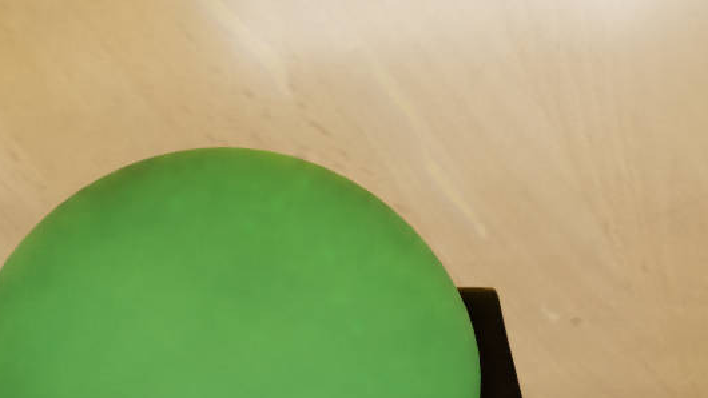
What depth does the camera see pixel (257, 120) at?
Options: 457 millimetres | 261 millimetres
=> 261 millimetres
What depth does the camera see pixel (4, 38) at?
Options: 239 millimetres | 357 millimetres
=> 239 millimetres
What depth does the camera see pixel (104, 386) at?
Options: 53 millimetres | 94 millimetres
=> 94 millimetres
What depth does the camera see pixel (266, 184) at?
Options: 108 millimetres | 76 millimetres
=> 108 millimetres
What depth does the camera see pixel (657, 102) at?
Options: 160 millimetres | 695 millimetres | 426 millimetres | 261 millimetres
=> 261 millimetres
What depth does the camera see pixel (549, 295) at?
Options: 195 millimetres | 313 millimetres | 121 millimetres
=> 313 millimetres
